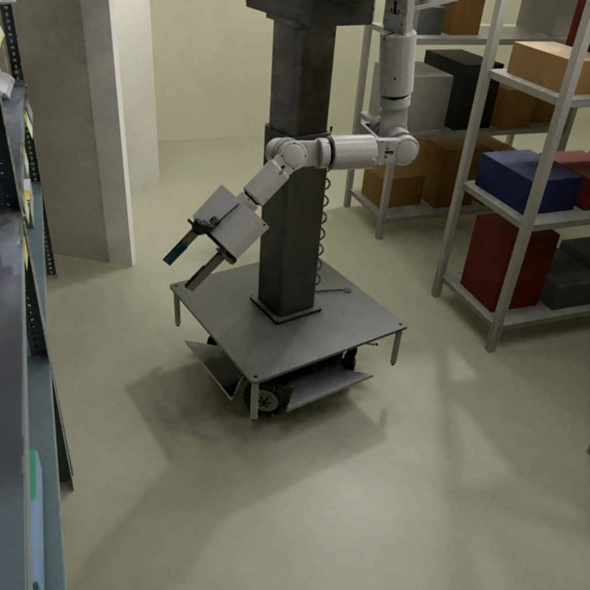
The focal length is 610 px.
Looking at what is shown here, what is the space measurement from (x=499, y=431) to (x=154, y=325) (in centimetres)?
129.8

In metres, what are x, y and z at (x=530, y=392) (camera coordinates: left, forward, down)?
(-0.832, 2.147, 0.343)

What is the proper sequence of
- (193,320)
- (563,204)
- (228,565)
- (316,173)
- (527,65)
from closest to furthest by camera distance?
(228,565)
(316,173)
(527,65)
(563,204)
(193,320)

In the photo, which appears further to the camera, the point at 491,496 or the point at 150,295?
the point at 150,295

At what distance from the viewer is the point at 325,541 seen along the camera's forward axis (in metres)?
1.583

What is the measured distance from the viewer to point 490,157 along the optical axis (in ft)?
7.348

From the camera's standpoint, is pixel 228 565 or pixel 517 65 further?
pixel 517 65

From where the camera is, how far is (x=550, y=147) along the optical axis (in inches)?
74.47

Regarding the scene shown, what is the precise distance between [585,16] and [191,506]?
1739 mm

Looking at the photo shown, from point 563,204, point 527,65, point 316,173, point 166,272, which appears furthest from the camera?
point 166,272

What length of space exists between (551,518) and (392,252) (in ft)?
5.044

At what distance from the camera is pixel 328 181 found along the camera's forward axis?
1829 mm

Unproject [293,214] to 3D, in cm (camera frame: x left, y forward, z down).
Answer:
(0.4, 172.5, -22.9)

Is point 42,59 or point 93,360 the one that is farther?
point 42,59

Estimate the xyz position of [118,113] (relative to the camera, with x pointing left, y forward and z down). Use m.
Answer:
(0.673, 2.327, -0.693)

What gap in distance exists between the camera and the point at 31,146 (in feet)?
7.509

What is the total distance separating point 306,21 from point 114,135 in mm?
1232

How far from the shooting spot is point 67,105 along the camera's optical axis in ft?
7.714

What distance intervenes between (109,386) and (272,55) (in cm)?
117.1

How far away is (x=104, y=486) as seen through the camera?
1684 millimetres

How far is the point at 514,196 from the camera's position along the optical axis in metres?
2.149

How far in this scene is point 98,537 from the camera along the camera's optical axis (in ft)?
5.081

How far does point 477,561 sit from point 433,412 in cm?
54.8
